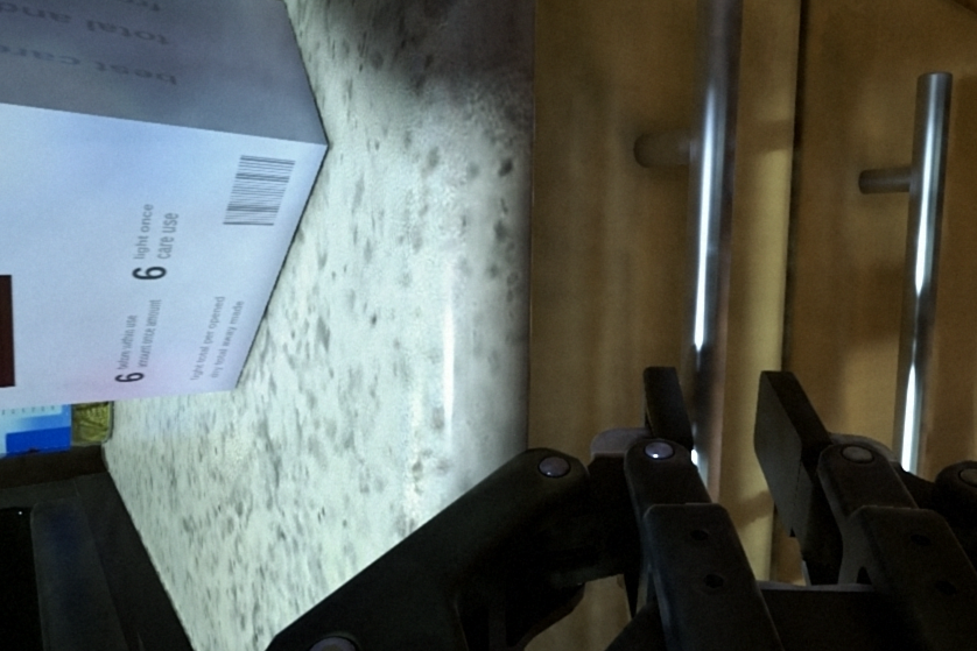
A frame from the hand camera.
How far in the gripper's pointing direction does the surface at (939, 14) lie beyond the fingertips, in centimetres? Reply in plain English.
Only counting the approach direction, the surface at (939, 14) is forward of the fingertip plane by 18.2 centimetres.
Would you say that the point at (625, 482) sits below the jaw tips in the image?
Yes.
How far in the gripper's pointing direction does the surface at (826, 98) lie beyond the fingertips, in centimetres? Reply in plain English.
Only counting the approach direction, the surface at (826, 98) is forward of the fingertip plane by 11.8 centimetres.
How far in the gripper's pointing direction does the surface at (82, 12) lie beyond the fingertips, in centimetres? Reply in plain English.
Only counting the approach direction, the surface at (82, 12) is forward of the fingertip plane by 0.9 centimetres.
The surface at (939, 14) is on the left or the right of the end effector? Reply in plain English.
For alignment with the surface at (939, 14), the direction of travel is right.
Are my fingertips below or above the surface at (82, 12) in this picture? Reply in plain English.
In the picture, the fingertips are below the surface at (82, 12).
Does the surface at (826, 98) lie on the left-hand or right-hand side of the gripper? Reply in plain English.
With the gripper as reference, the surface at (826, 98) sits to the right.
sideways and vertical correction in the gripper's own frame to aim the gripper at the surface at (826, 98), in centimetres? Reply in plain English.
In the tool frame, pointing the fingers straight at the surface at (826, 98) calls for a shift of 5.5 centimetres to the right and 6.5 centimetres up.
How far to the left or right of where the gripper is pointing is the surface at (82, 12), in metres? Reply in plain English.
The arm's lateral step to align the jaws with the surface at (82, 12) is 0.138 metres to the left.
